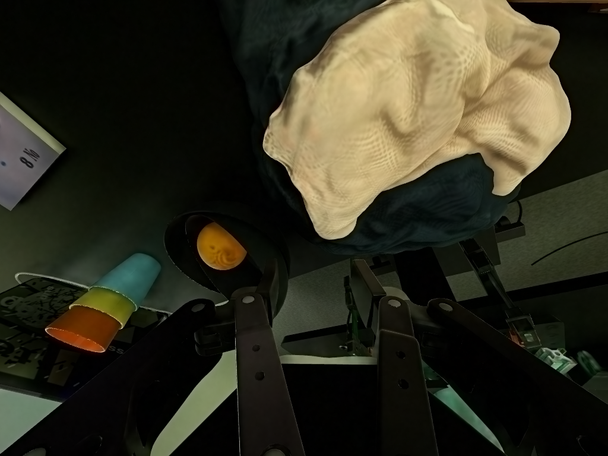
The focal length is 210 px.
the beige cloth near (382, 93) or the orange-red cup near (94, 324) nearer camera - the beige cloth
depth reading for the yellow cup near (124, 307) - 336 mm
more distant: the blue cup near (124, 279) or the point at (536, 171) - the blue cup near (124, 279)
